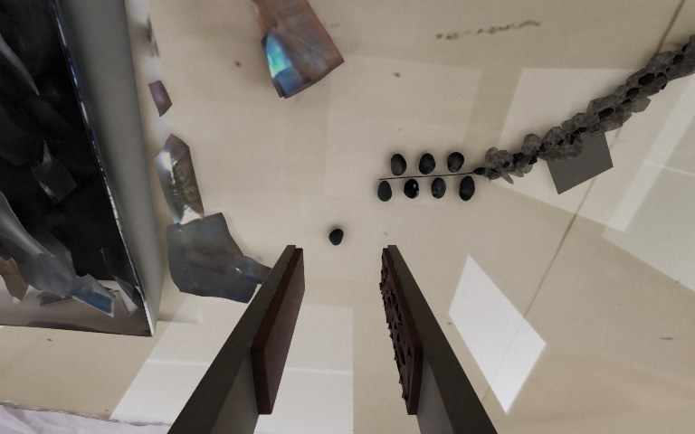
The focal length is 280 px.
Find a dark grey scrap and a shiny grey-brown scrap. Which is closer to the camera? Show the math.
Dark grey scrap: pixel (204, 261), depth ≈ 25.7 cm
Shiny grey-brown scrap: pixel (173, 186), depth ≈ 23.1 cm
Depths: 23.1 < 25.7
Closer to the camera: shiny grey-brown scrap
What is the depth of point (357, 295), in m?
0.29
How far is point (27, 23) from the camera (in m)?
0.17
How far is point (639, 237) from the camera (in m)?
0.26
